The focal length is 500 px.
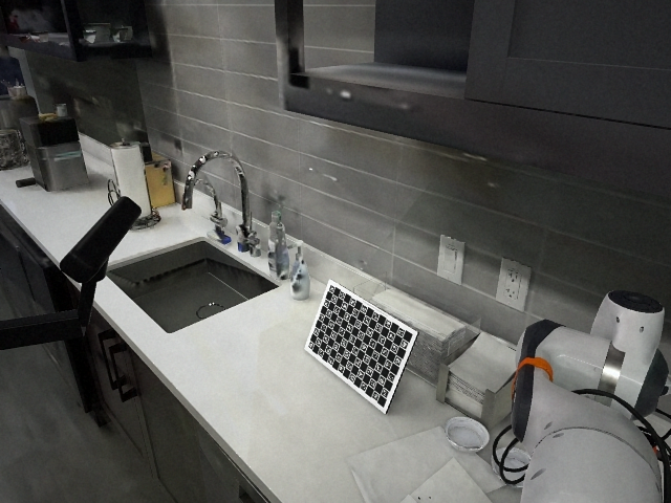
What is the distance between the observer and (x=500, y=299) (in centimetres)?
116.8

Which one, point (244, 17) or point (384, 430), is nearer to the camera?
point (384, 430)

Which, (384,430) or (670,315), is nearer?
(670,315)

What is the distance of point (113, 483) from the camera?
195.6 cm

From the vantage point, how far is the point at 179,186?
2.251 metres

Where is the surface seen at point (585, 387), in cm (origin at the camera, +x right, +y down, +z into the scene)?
(32.9, 17.9, 65.8)

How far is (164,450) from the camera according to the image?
1618 mm

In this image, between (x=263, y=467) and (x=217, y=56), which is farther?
(x=217, y=56)

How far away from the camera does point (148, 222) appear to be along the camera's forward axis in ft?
6.789

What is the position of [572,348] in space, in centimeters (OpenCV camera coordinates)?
(31.9, 13.0, 67.3)

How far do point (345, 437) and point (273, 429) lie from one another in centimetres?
15.9

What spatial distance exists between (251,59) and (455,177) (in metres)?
0.835

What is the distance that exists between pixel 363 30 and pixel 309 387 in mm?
883

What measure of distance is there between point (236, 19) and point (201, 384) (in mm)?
1131

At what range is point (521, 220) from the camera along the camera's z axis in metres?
1.073

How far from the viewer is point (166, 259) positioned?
1923 millimetres

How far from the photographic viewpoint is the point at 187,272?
200.8 centimetres

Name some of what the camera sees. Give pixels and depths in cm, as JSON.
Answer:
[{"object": "soap dispenser", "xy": [302, 279], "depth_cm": 153.2}, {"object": "paper napkin", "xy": [410, 456], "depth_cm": 102.3}, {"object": "napkins", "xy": [458, 395], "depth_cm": 113.0}, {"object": "shallow white container", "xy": [477, 431], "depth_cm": 108.0}]
